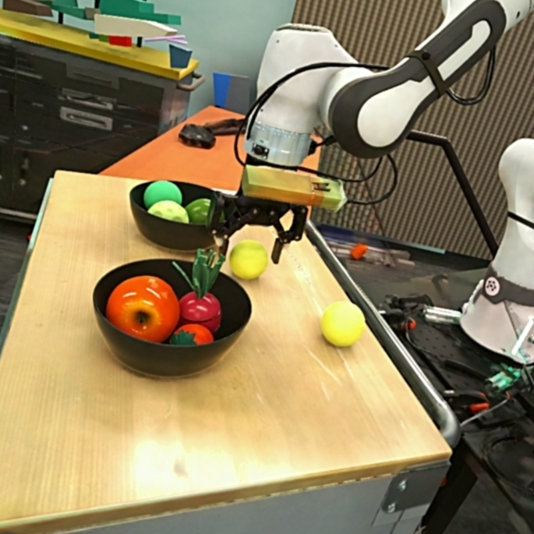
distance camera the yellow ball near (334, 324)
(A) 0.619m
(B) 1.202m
(A)
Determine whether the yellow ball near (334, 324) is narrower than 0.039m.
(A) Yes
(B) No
(B)
